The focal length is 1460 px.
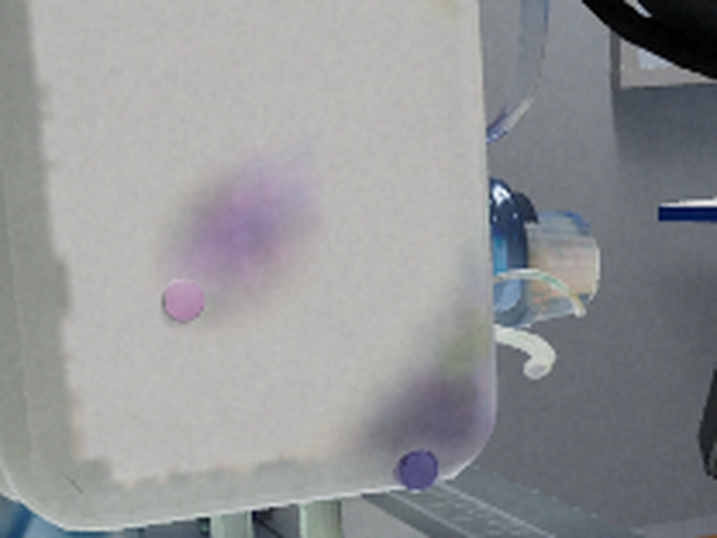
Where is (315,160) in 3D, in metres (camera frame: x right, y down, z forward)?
(-0.005, -0.013, 0.178)

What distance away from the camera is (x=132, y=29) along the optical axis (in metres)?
0.170

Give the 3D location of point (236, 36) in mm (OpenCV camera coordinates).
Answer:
(-15, -27, 175)

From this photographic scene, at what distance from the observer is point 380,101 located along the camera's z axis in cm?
18.1

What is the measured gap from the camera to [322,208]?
179 millimetres

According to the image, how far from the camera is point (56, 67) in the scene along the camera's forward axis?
16.8 cm

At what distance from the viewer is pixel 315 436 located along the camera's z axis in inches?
7.09

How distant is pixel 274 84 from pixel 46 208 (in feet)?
0.102

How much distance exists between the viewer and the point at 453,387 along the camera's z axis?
0.611ft

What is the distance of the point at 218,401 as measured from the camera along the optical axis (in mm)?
176

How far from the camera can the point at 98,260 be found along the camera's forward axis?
170 mm

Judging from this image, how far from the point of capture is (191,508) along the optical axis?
17.9cm

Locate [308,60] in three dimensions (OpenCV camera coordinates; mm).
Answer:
(-6, -25, 178)
